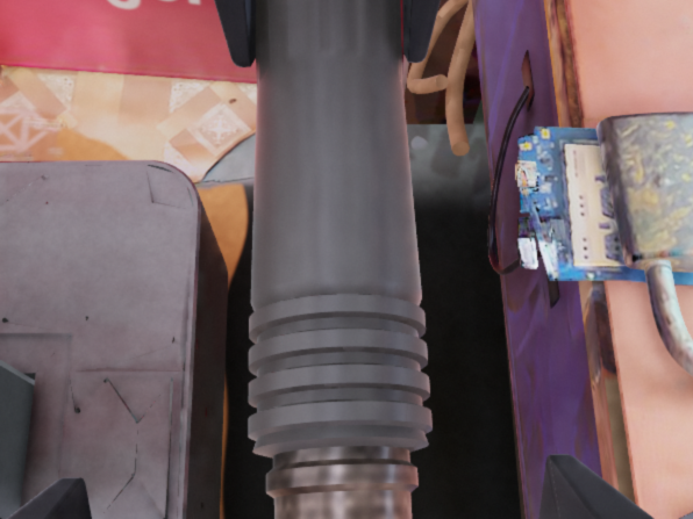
jaw tips to the weathered padlock forward along the tool axis: 0.116 meters
fingertip advance needed to reach the point at (674,367): 0.101 meters
jaw alignment to the dark grey tool handle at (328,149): right by 0.002 meters / up by 0.025 meters
gap fingertips the point at (355,91): 0.079 meters
